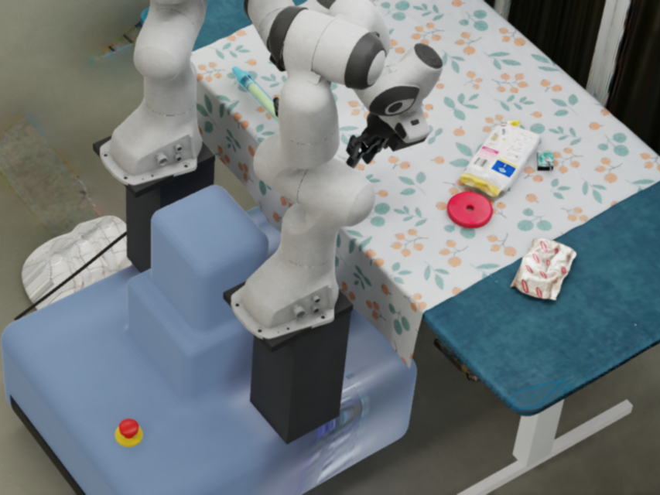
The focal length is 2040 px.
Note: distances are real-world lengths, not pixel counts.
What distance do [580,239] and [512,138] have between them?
0.294 meters

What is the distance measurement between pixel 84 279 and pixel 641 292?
144.4cm

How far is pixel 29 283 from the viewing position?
198.32 inches

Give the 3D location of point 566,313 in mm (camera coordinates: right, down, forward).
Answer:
(485, 135, 4183)

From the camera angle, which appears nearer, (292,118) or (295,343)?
(292,118)

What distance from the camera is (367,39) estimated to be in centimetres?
362.9

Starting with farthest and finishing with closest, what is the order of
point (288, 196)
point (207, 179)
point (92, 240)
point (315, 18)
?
1. point (92, 240)
2. point (207, 179)
3. point (288, 196)
4. point (315, 18)

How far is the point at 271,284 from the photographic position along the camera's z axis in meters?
4.052

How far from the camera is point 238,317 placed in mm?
4096

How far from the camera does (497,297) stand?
4.199 m

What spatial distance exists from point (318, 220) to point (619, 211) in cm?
81.2

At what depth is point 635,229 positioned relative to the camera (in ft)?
14.279

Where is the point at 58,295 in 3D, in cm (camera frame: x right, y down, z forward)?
(-66.3, 11.6, 497.4)

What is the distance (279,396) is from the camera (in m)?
4.309

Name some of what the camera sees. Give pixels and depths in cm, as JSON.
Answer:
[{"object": "shiny cream snack packet", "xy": [547, 271], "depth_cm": 421.0}, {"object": "red round disc", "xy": [480, 206], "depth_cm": 434.7}]

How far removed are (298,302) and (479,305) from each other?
0.389 m

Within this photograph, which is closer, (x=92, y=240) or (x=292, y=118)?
(x=292, y=118)

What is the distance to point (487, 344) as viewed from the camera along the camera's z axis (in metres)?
4.114
